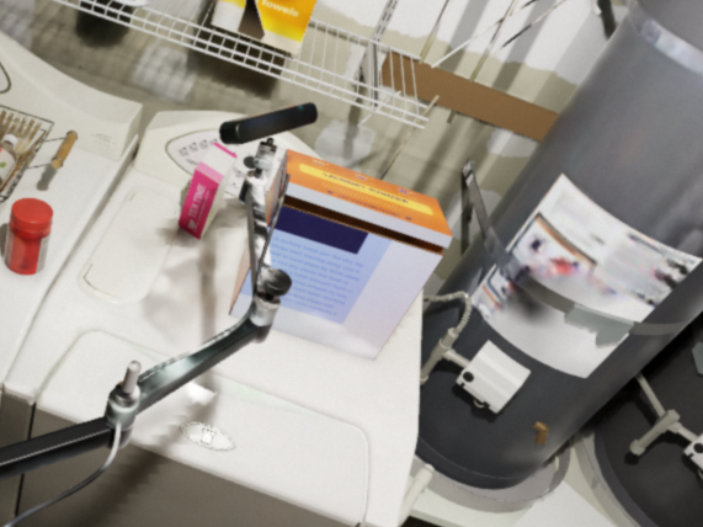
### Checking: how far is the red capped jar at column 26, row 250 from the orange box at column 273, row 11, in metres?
Around 0.64 metres

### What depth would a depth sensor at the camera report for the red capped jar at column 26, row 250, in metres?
Around 1.11 metres

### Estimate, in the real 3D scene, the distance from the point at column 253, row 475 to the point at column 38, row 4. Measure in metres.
Around 1.21 metres

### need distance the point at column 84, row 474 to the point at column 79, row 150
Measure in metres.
Around 0.66 metres

